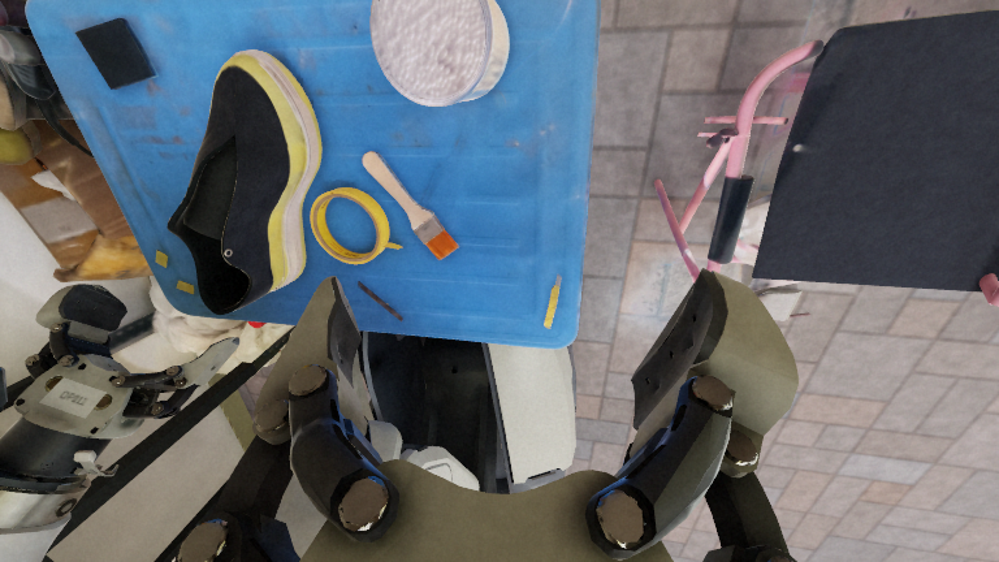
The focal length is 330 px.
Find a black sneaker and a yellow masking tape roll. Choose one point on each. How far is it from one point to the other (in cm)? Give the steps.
Black sneaker: pixel (262, 230), depth ≈ 34.5 cm
Yellow masking tape roll: pixel (344, 191), depth ≈ 36.3 cm
Gap across the image ≈ 8.9 cm
Depth gap = 36.3 - 34.5 = 1.8 cm
Distance = sqrt(gap across the image^2 + depth gap^2) = sqrt(8.9^2 + 1.8^2) = 9.1 cm
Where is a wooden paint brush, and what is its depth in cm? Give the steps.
Pixel: (440, 240)
Opposite edges: (369, 151), (448, 254)
Size in pixels = sqrt((448 - 369)^2 + (254 - 151)^2) = 130 px
Physical size ≈ 13.8 cm
Distance = focal length * physical size / size in pixels = 330 * 13.8 / 130 = 35.0 cm
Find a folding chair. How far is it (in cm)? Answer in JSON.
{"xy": [904, 116], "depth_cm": 45.1}
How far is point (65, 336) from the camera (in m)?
0.279
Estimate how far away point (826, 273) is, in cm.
55.9
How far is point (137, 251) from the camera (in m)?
0.818
